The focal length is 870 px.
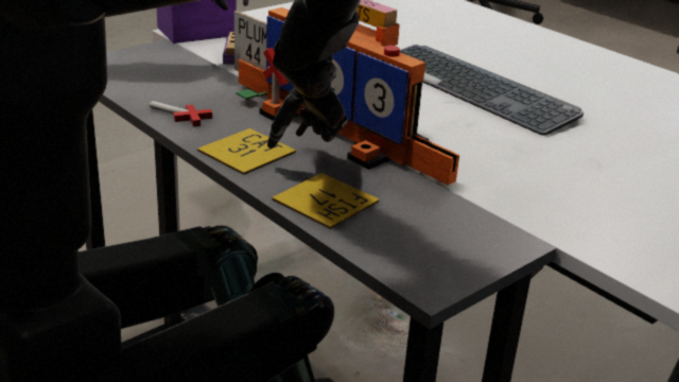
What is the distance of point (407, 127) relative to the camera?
1.331 metres

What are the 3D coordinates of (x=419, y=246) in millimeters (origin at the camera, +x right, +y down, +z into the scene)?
(107, 75, 1160)

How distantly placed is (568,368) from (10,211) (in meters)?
1.487

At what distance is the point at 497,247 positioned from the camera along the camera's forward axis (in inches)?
45.99

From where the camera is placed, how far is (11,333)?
3.611 feet

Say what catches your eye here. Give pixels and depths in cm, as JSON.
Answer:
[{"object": "cat tile", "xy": [249, 153], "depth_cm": 136.1}, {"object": "fish tile", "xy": [320, 190], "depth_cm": 126.9}, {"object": "keyboard", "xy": [526, 114], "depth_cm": 153.8}]

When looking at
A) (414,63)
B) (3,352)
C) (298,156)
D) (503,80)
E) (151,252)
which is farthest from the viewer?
(503,80)

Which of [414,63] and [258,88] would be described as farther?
[258,88]

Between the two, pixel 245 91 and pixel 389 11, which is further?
pixel 245 91

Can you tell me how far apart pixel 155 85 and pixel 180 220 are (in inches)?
42.51

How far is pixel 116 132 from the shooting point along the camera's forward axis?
10.245 feet

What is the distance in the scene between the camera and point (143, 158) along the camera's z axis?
2.956 meters

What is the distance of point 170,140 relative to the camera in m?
1.398

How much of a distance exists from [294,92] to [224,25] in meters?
0.628

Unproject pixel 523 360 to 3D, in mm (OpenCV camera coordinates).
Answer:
(454, 417, 2137)

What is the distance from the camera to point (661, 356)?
2.180 metres

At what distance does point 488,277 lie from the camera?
1105mm

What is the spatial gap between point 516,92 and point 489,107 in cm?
8.1
